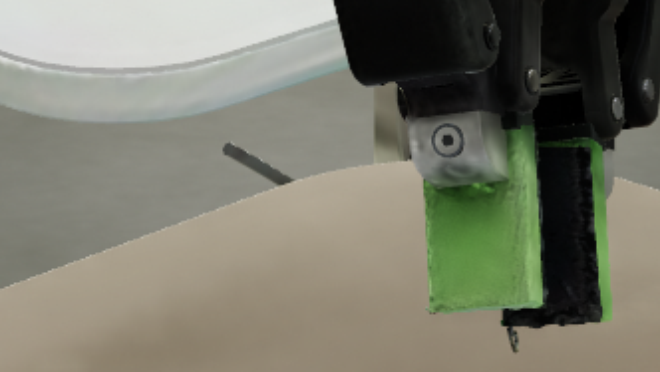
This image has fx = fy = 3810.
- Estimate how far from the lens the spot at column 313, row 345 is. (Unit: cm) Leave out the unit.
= 95.3
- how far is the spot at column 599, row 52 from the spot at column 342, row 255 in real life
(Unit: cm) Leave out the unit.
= 23.3
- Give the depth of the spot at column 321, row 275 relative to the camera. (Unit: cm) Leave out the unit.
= 99.5
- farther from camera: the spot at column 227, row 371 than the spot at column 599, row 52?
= Yes.
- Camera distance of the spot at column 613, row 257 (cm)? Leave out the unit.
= 100.7
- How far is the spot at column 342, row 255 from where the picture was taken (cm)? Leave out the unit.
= 100.8
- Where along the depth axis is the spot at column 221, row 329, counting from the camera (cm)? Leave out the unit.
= 96.2
